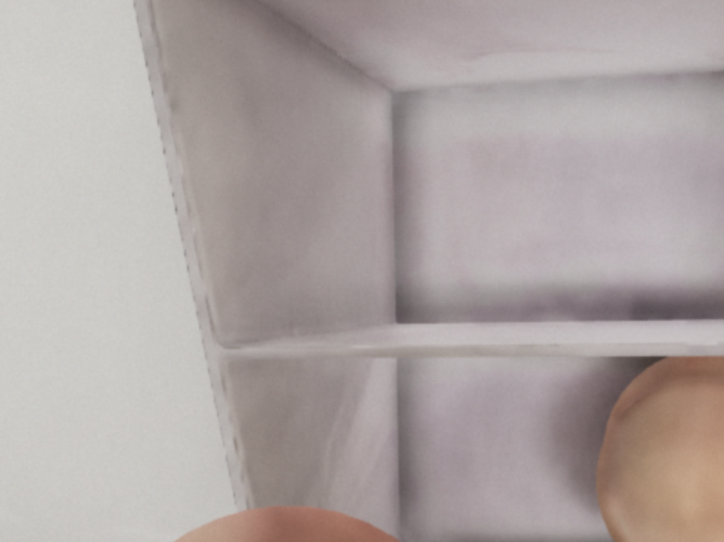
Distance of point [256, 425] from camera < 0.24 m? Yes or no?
Yes
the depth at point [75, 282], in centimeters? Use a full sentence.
Looking through the camera, point [75, 282] is about 25 cm away.
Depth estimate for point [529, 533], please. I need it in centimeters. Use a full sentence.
The camera sees point [529, 533] at a depth of 22 cm.
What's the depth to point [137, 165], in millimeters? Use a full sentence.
Point [137, 165] has a depth from the camera of 247 mm.
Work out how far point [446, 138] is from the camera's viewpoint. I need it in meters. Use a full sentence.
Along the camera's viewing axis, point [446, 138] is 0.23 m out.
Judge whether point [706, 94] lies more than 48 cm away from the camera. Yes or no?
No
